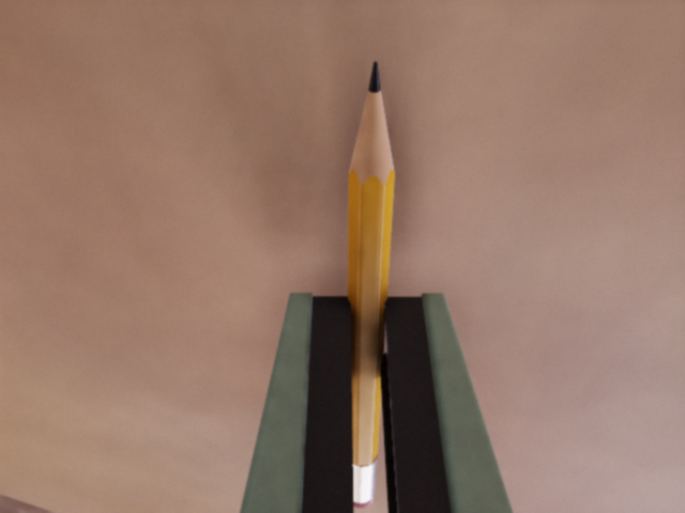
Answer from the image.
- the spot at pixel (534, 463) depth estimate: 19.6 cm
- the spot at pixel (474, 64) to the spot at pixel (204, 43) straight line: 4.7 cm
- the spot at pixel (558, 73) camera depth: 11.6 cm
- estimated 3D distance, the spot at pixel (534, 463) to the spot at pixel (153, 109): 14.9 cm
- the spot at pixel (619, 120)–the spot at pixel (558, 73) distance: 1.6 cm
